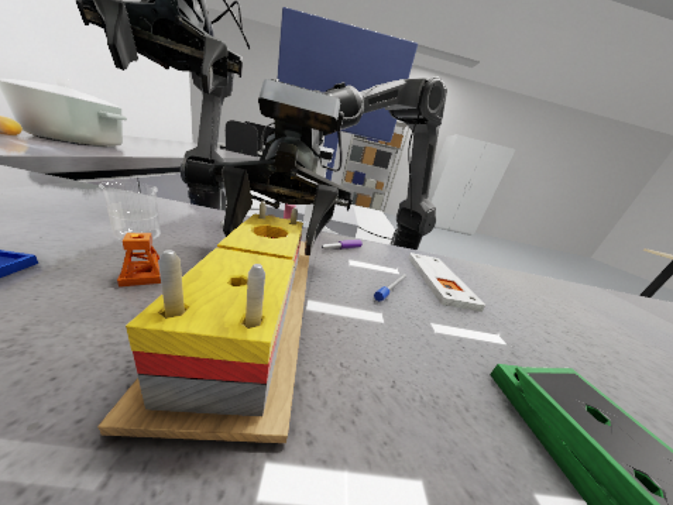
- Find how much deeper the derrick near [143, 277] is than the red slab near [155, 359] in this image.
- 9.9 cm
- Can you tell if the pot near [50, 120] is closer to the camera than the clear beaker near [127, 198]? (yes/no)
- No
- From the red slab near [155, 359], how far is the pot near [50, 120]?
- 104.8 cm
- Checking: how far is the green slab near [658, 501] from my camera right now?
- 9.8 cm
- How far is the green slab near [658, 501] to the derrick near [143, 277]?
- 34.3 cm
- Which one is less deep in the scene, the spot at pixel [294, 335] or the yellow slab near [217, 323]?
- The yellow slab near [217, 323]
